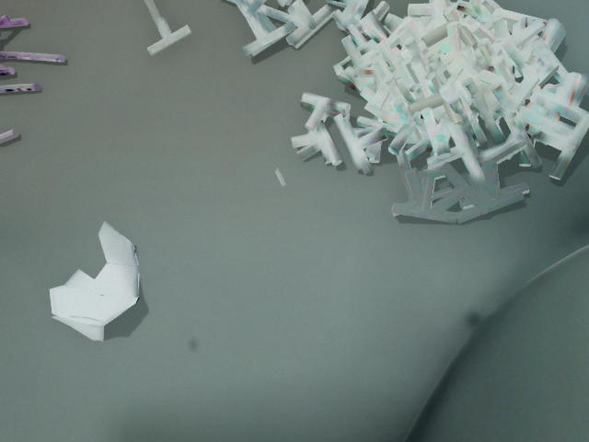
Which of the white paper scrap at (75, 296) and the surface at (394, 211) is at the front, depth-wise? surface at (394, 211)
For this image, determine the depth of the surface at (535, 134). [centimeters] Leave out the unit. 11.6
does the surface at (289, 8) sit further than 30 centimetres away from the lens No
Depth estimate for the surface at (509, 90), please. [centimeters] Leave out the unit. 11.8
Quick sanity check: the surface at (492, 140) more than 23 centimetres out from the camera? No
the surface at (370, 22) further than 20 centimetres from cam No
